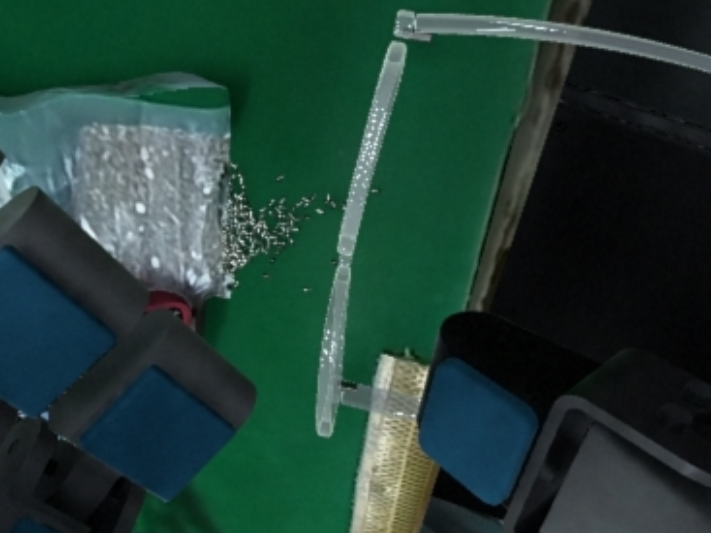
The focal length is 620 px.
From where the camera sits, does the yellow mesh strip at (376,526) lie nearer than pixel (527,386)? no
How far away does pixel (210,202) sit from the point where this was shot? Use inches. 8.6in
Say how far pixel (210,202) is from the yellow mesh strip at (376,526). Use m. 0.178m
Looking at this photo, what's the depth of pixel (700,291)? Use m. 0.649m
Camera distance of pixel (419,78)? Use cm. 19.4cm
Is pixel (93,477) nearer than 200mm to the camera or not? yes
